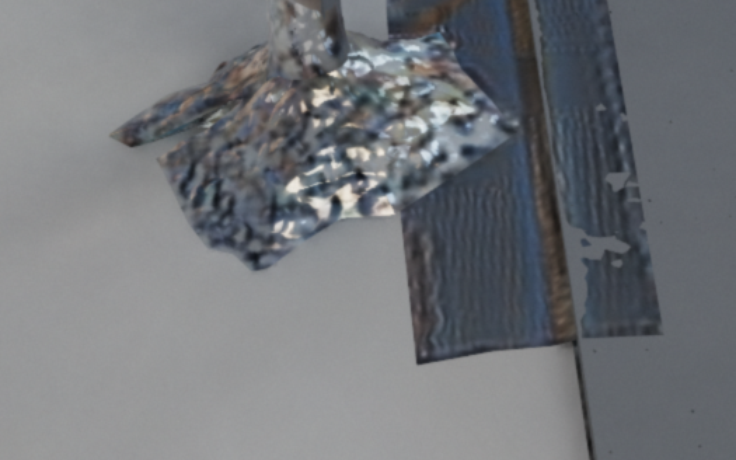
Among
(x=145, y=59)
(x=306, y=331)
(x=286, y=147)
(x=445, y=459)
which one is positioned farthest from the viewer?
(x=145, y=59)

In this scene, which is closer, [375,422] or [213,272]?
[375,422]

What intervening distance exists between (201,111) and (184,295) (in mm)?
52

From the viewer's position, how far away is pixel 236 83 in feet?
1.234

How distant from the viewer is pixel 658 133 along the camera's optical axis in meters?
0.359

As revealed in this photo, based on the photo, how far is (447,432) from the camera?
1.016ft

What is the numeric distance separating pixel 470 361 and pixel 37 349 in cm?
8.4

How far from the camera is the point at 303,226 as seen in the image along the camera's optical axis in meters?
0.349

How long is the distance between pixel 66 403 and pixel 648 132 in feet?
0.441

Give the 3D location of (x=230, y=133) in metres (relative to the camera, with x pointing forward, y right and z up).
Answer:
(0.367, -0.030, 0.021)

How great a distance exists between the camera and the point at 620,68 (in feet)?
1.234

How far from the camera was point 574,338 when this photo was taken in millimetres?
320

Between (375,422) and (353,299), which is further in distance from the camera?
(353,299)

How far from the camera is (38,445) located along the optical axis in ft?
1.033

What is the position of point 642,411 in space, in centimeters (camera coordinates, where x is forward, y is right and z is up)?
(30.6, 5.0, -3.3)

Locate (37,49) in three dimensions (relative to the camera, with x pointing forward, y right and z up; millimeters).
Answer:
(400, -78, 42)

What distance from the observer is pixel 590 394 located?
1.015 ft

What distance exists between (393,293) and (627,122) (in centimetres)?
6.8

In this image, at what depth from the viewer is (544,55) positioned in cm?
38.1

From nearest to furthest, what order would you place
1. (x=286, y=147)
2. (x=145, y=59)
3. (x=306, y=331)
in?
(x=306, y=331) < (x=286, y=147) < (x=145, y=59)

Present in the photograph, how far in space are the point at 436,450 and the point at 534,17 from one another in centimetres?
12.6

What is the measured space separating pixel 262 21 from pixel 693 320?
0.450 feet

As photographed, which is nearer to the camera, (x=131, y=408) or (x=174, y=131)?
(x=131, y=408)
